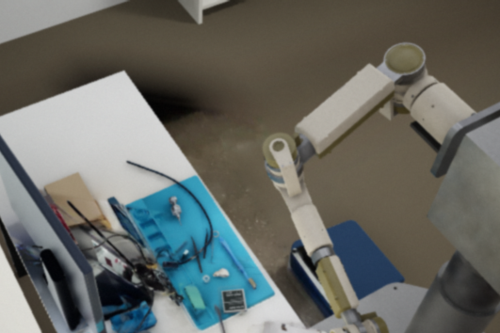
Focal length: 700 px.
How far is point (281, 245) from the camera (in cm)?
277.8
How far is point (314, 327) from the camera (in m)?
2.170
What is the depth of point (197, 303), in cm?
171.1
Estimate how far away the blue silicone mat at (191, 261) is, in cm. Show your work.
Real span ≈ 22.2 cm
Endpoints: (167, 278), (235, 233)
Apparent span = √((235 - 167)² + (278 - 233)²) = 82 px
Depth = focal length · real span / apparent span = 700 · 22.2 / 82 = 189.5 cm
